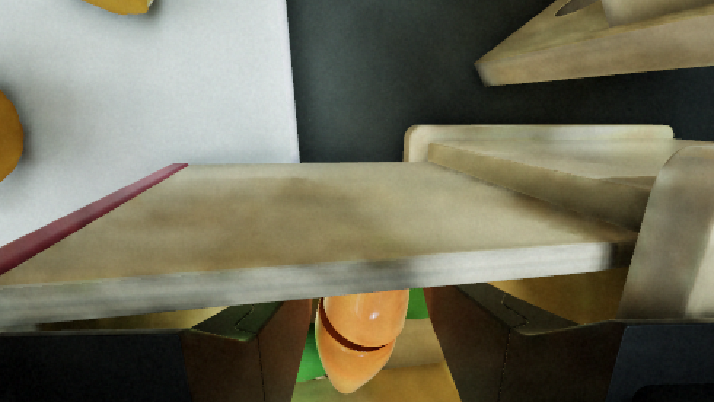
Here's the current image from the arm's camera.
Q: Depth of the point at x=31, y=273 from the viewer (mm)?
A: Roughly 40 mm.
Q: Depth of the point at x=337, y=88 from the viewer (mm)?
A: Roughly 133 mm.
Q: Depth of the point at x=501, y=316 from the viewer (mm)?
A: Roughly 66 mm.
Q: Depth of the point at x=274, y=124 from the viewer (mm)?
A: Roughly 123 mm.
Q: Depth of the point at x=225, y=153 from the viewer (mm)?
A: Roughly 121 mm.
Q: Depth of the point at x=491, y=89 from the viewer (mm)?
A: Roughly 149 mm.
